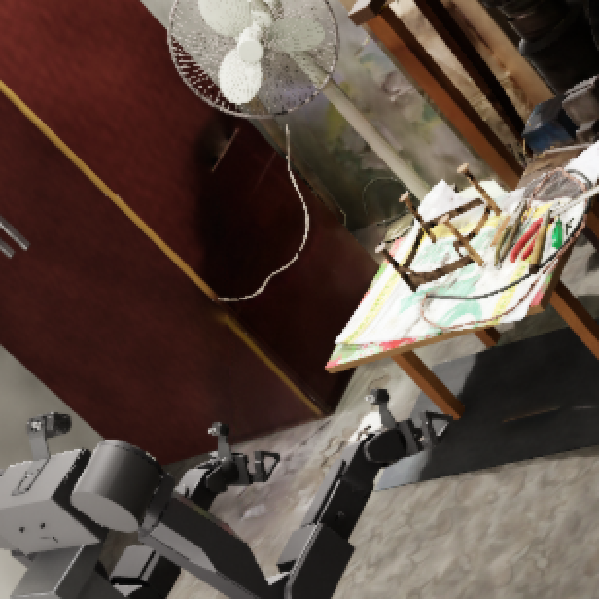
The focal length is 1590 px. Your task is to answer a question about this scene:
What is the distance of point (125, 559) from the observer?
3132mm

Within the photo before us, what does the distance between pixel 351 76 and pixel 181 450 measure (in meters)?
1.223

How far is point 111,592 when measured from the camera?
8.812 feet

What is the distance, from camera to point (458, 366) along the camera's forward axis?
13.304ft

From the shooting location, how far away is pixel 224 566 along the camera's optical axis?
101.98 inches

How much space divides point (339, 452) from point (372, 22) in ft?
3.690

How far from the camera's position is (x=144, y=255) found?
4.183 meters

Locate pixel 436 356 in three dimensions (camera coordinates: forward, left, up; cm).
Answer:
(418.5, -36.2, -15.1)

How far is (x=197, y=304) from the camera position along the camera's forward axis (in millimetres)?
4243

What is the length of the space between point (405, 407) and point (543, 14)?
3.414 ft

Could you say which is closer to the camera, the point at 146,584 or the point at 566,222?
the point at 146,584

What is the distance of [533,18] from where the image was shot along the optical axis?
389.4 cm

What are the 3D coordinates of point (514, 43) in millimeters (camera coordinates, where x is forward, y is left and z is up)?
(4145, -556, 659)

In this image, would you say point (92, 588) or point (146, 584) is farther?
point (146, 584)

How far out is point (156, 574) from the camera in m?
3.082

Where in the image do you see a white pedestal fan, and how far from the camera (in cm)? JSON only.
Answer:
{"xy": [257, 28], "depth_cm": 420.5}

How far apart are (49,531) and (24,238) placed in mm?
1777

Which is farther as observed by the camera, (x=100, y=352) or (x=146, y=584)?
(x=100, y=352)
